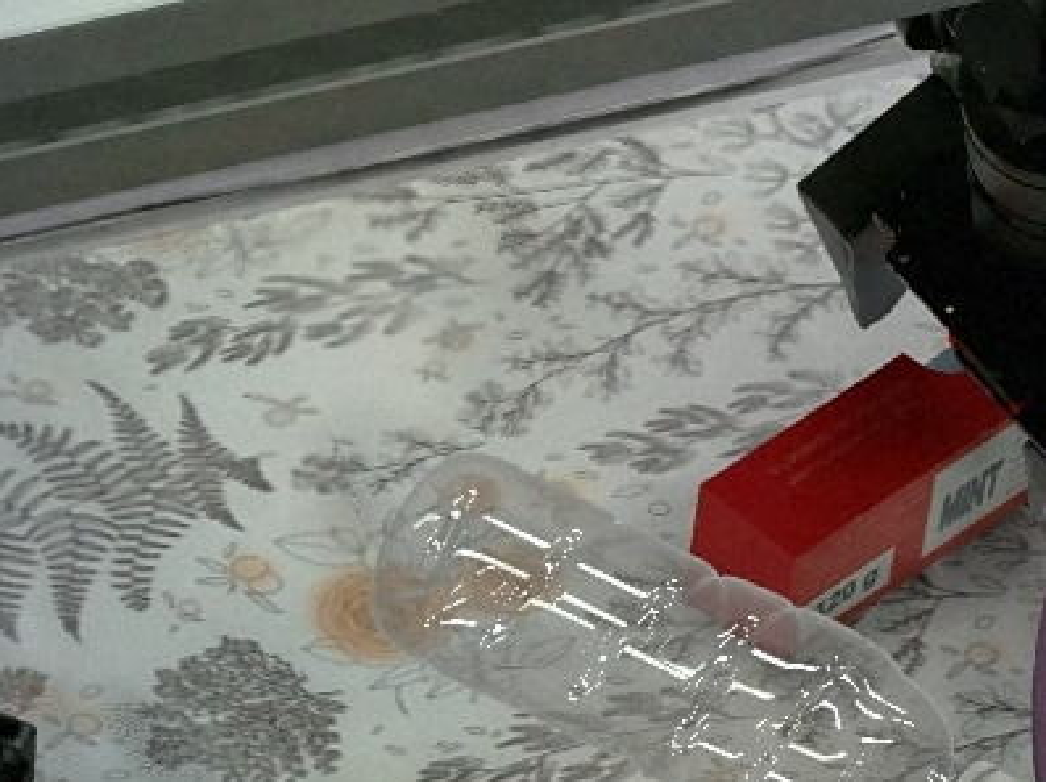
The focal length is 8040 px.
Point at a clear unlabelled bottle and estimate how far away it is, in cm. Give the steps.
Position in the image: (773, 712)
Edge pixels: (634, 765), (729, 576)
Apparent span = sqrt((729 - 634)**2 + (765 - 576)**2) = 212 px
Actual span ~ 6.0 cm
Distance = focal length * actual span / apparent span = 8040 * 6.0 / 212 = 227.5 cm
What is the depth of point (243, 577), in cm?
237.5
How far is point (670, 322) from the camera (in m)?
2.469
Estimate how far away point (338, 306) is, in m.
2.465
